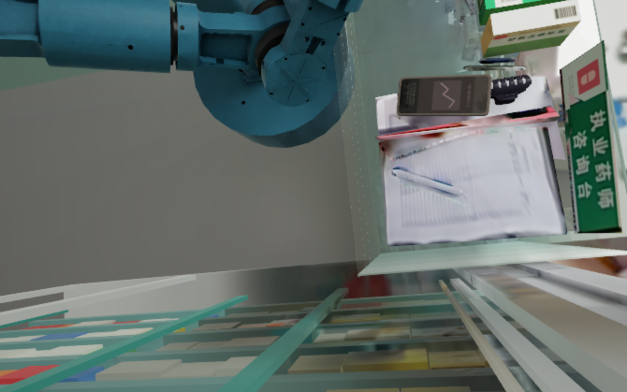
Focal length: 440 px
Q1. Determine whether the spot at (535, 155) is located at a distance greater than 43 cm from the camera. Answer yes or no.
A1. Yes.

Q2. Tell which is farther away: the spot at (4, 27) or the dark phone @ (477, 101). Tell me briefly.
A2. I'd go with the dark phone @ (477, 101).

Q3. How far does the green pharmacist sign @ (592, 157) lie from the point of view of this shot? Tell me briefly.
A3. I'd say 72.3 cm.

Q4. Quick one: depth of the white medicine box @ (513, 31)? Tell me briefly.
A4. Close to 72.0 cm.

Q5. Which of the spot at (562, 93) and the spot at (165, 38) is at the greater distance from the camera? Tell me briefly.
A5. Looks like the spot at (562, 93).

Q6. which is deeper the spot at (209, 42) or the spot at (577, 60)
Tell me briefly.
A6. I think the spot at (577, 60).

